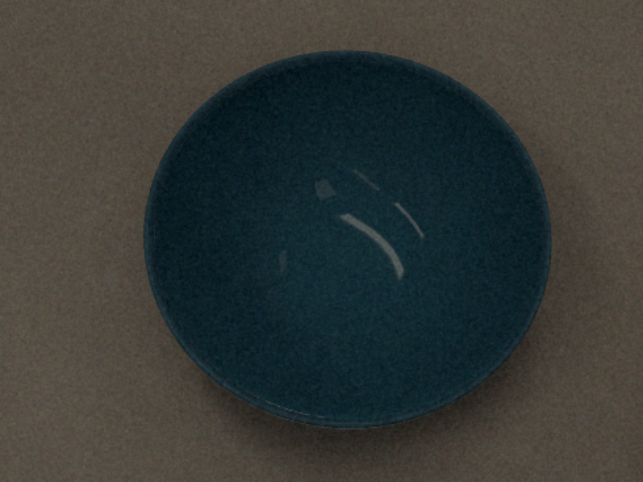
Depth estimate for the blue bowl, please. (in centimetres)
35 cm.
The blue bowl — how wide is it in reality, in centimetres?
15 cm.
